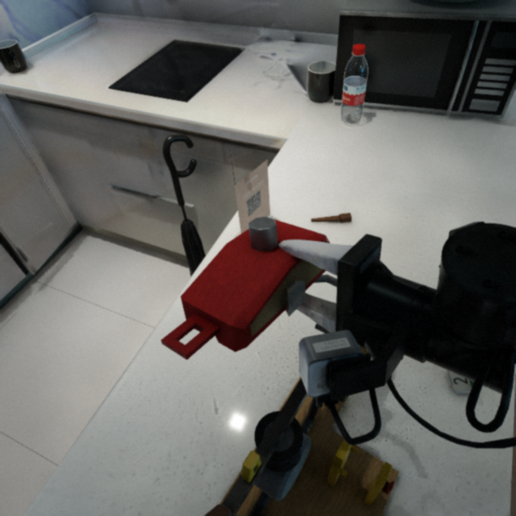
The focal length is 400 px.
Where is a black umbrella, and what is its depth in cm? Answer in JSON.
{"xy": [194, 255], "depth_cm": 151.6}
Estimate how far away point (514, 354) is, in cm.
26.3
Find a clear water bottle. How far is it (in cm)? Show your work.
Location: (355, 89)
Edges: (350, 124), (358, 55)
Apparent size = √((358 − 350)² + (124 − 55)²) = 69 px
Physical size ≈ 18.4 cm
Distance from the camera = focal length × physical size / apparent size = 400 × 18.4 / 69 = 106.7 cm
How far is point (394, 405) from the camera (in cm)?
62.1
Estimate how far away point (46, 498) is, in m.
0.567
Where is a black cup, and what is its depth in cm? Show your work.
Location: (314, 88)
Edges: (319, 103), (322, 61)
Apparent size = √((322 − 319)² + (103 − 61)²) = 42 px
Physical size ≈ 12.9 cm
Distance from the camera = focal length × physical size / apparent size = 400 × 12.9 / 42 = 122.9 cm
